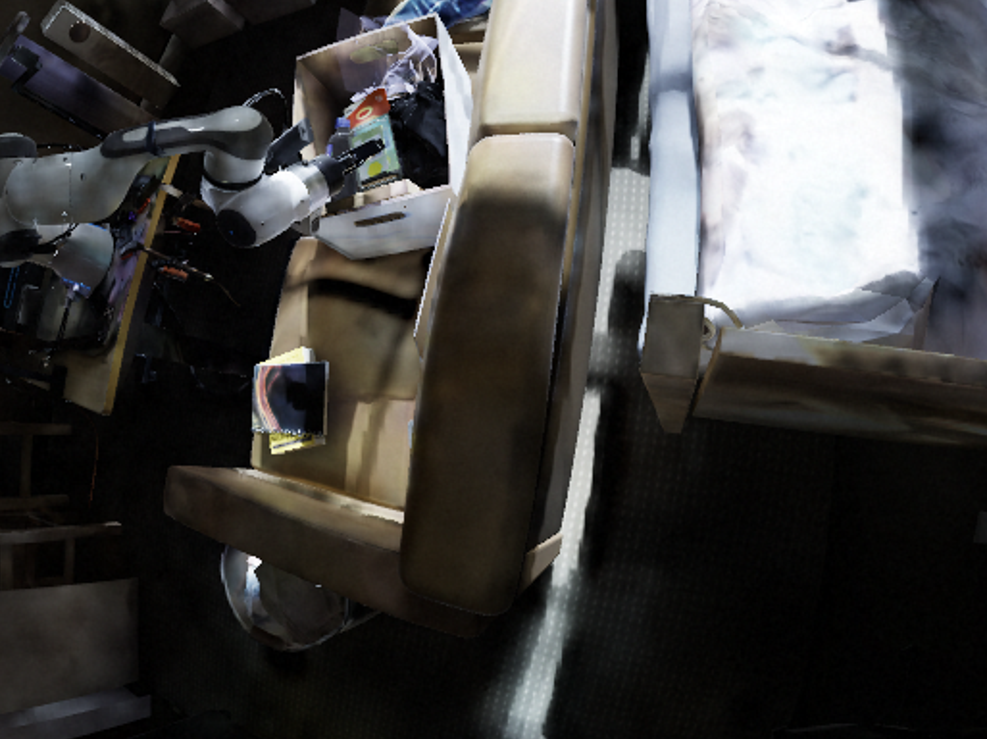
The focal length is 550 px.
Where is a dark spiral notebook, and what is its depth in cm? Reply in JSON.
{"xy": [276, 399], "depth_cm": 114.5}
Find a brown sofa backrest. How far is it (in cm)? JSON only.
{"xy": [474, 303], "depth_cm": 63.9}
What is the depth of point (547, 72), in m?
0.661
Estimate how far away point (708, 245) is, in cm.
64.2
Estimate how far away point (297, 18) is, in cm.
222.4
